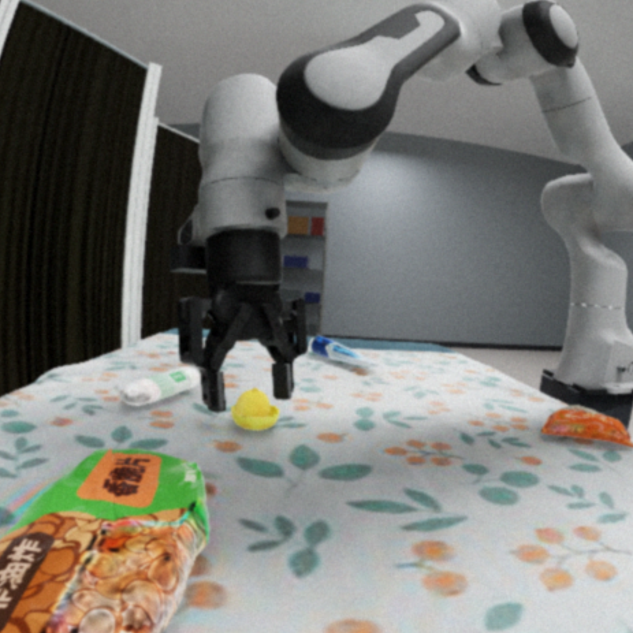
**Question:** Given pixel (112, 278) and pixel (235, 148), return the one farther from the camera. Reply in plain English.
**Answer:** Pixel (112, 278) lies farther out.

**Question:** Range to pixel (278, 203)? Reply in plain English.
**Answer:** Looks like 37.3 cm.

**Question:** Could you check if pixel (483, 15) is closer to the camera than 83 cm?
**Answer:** Yes

